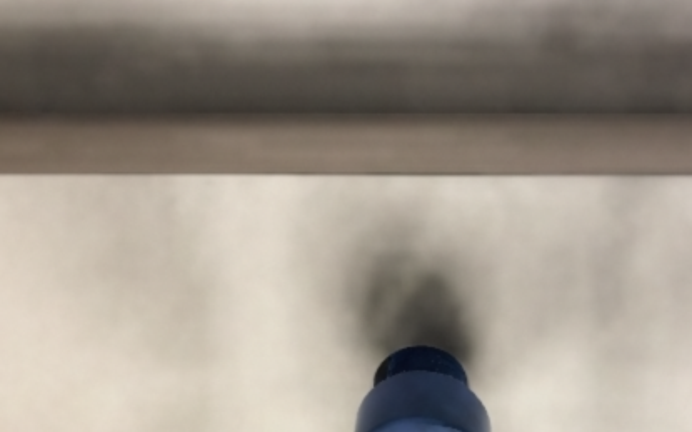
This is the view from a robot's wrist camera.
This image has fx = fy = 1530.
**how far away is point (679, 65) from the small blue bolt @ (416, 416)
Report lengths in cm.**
4.4 cm

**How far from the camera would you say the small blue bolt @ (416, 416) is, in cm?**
13.4 cm

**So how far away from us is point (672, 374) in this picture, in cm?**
14.7 cm

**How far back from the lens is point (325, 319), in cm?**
14.6 cm

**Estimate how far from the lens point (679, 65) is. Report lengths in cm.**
14.7 cm

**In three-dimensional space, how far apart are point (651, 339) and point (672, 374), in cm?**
0.5 cm

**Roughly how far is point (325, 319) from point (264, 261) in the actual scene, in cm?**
0.8 cm

